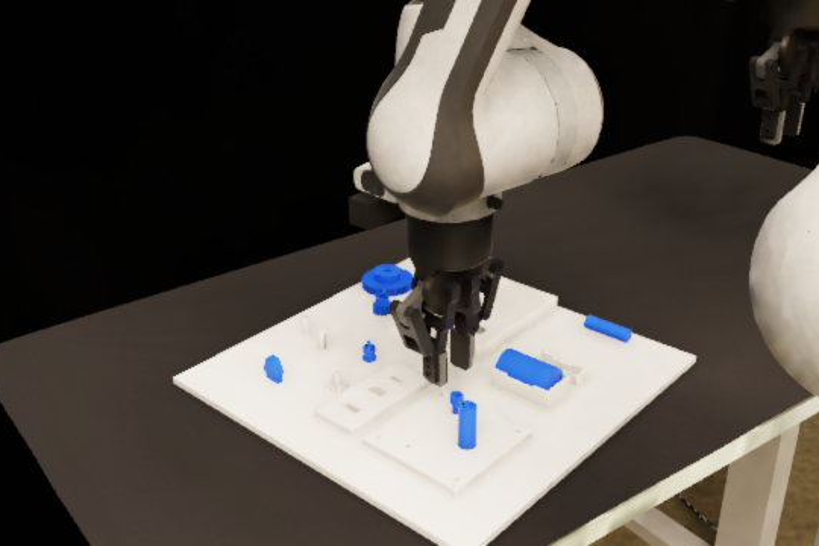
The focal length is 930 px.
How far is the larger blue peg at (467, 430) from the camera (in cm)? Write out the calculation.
Real size ≈ 4.6 cm
Endpoints: (467, 400), (467, 450)
Size in the image = 450 − 400 = 50 px
Depth = focal length × real size / size in the image = 930 × 4.6 / 50 = 85.6 cm
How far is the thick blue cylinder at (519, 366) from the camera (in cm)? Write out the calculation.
Real size ≈ 6.1 cm
Endpoints: (499, 358), (557, 382)
Size in the image = √((557 − 499)² + (382 − 358)²) = 63 px
Depth = focal length × real size / size in the image = 930 × 6.1 / 63 = 90.0 cm
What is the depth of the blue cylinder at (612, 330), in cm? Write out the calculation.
Real size ≈ 5.1 cm
Endpoints: (585, 320), (630, 337)
Size in the image = √((630 − 585)² + (337 − 320)²) = 48 px
Depth = focal length × real size / size in the image = 930 × 5.1 / 48 = 98.8 cm
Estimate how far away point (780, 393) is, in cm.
90.4
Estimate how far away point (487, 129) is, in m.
0.602
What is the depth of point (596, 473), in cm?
80.7
